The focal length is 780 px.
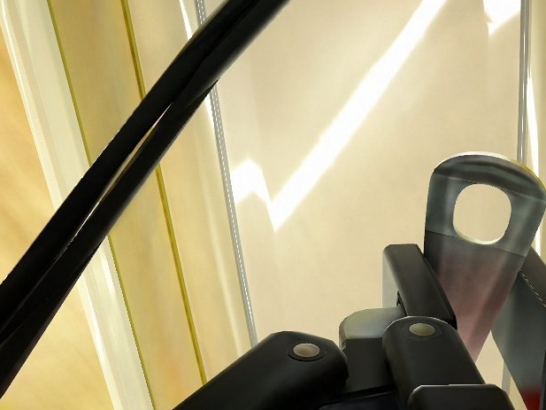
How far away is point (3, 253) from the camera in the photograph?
0.682 ft

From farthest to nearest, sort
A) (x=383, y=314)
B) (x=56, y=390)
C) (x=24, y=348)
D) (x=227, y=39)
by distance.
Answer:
(x=56, y=390), (x=383, y=314), (x=227, y=39), (x=24, y=348)

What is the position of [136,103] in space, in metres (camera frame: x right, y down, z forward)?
(-0.028, -0.021, 0.163)

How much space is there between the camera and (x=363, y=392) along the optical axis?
11.6 centimetres

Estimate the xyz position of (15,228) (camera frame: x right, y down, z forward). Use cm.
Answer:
(-6.8, 0.6, 20.4)

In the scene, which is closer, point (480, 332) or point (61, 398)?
point (480, 332)

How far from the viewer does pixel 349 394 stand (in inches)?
4.55

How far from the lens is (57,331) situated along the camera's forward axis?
0.222 meters

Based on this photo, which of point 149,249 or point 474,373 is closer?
point 474,373

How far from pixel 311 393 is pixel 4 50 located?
11.4cm

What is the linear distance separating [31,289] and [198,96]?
1.29 inches

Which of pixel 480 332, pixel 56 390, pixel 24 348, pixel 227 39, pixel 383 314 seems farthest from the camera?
pixel 56 390

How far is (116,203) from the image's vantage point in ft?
0.301

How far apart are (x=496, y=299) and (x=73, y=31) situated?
9.5 centimetres

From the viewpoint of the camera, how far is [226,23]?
0.104m

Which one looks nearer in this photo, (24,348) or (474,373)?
(24,348)

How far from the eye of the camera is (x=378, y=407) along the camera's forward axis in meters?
0.117

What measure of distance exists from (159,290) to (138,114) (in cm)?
8.1

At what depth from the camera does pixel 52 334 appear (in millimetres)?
223

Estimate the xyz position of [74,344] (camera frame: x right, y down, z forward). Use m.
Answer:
(-0.057, 0.040, 0.225)

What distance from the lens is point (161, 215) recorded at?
17.9cm

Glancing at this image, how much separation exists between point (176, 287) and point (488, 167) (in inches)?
3.35
